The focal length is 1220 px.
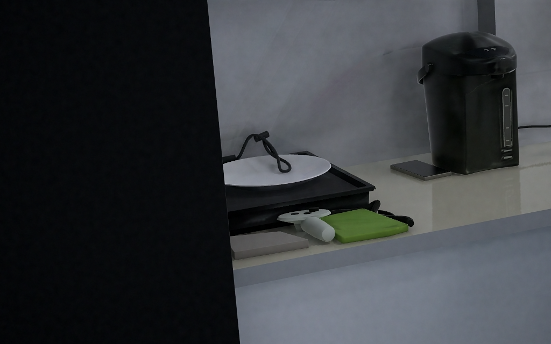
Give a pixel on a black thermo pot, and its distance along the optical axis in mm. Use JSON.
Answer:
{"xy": [464, 61], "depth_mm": 2719}

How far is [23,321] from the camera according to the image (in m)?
2.108

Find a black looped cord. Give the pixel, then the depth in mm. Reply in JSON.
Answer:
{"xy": [231, 158], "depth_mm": 2835}

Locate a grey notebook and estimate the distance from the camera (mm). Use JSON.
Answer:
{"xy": [280, 238], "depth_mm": 2384}

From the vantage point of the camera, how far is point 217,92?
2827mm

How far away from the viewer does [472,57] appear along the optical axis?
2721 millimetres

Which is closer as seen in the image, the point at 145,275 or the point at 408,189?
the point at 145,275

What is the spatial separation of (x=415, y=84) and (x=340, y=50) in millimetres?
219

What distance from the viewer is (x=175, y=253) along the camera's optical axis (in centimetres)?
217.8

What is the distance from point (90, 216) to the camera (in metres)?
2.112

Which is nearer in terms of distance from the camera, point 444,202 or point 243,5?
point 444,202

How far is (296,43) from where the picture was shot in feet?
9.415

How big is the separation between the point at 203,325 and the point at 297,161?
0.673m

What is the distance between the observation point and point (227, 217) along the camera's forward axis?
219.9cm

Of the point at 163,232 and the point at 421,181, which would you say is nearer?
the point at 163,232

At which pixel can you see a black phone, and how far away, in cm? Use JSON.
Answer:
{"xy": [422, 169], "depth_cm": 285.4}

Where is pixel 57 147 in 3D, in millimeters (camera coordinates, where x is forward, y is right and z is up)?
(2068, -369, 41)

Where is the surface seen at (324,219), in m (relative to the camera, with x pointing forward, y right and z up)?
(2.493, 0.099, -0.097)

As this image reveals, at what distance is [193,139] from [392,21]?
95.2 centimetres

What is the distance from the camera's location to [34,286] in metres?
2.102

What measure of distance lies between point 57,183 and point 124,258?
183 mm
